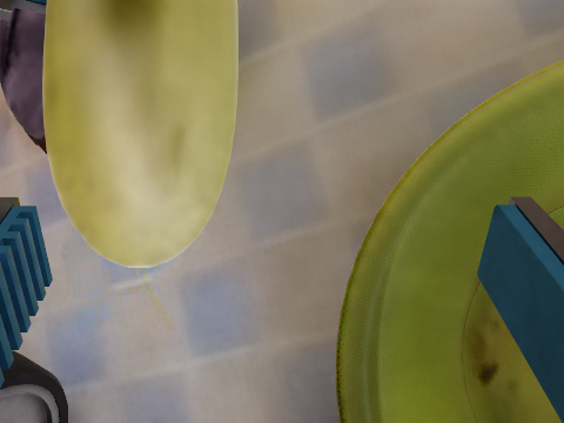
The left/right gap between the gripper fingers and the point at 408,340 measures 0.084m right.
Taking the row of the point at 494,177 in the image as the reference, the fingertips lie below it.
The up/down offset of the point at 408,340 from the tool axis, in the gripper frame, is 0.158m down.
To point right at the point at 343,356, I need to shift 0.045m right and 0.150m down.
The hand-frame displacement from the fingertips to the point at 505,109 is 0.118m right, 0.037m down and 0.164m forward.
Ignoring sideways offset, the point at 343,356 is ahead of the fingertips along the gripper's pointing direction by 0.118m.
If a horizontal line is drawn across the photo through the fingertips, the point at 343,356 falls below it.
